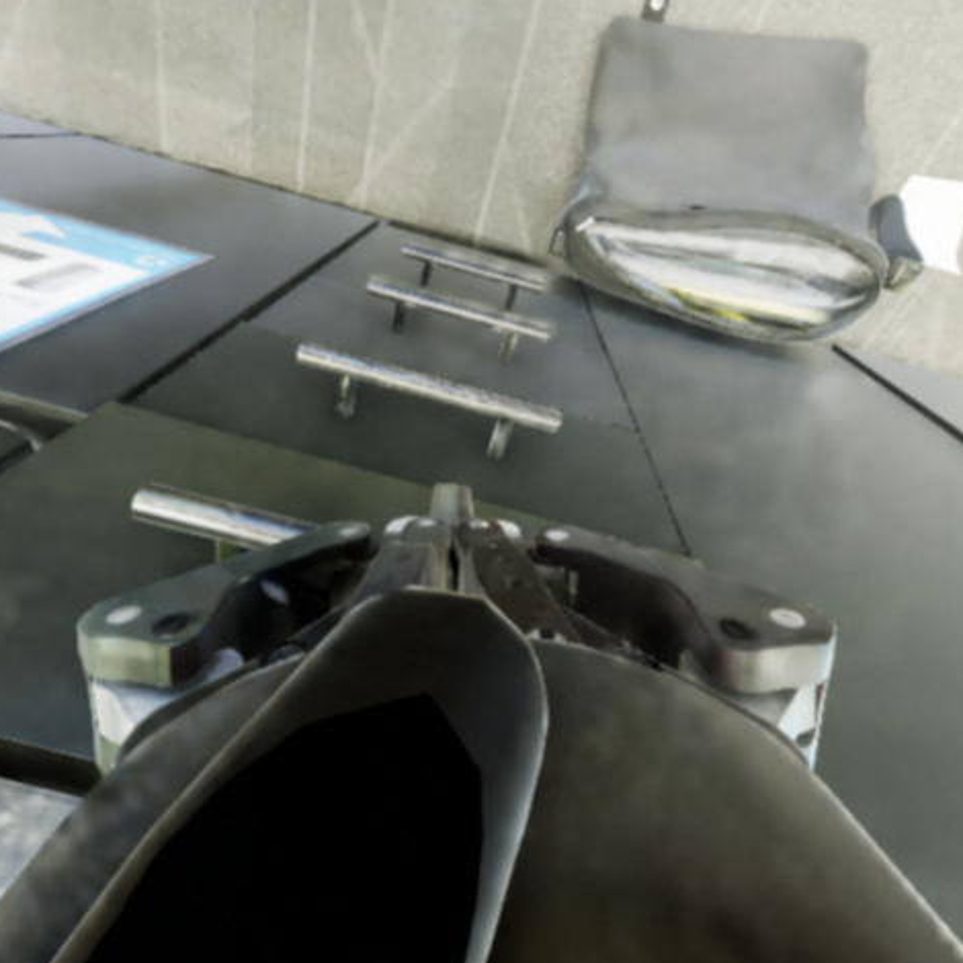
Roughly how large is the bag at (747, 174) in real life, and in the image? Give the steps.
Actual size ~ 45.5 cm
Endpoints: (586, 130), (907, 219)
Size in pixels = sqrt((907 - 586)**2 + (219 - 130)**2) = 333 px
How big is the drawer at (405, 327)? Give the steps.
Actual size ~ 30.2 cm
Endpoints: (287, 294), (620, 388)
Size in pixels = sqrt((620 - 287)**2 + (388 - 294)**2) = 346 px
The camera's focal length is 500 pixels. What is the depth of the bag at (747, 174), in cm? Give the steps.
Depth = focal length * actual size / size in pixels = 500 * 45.5 / 333 = 68.3 cm
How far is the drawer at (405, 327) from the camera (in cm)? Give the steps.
Depth = focal length * actual size / size in pixels = 500 * 30.2 / 346 = 43.6 cm
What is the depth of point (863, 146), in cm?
70.0
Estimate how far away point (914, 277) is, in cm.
58.3
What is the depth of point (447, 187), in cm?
79.6
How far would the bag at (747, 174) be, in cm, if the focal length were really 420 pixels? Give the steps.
Depth = focal length * actual size / size in pixels = 420 * 45.5 / 333 = 57.4 cm
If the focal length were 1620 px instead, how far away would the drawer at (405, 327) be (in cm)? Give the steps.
Depth = focal length * actual size / size in pixels = 1620 * 30.2 / 346 = 141.4 cm
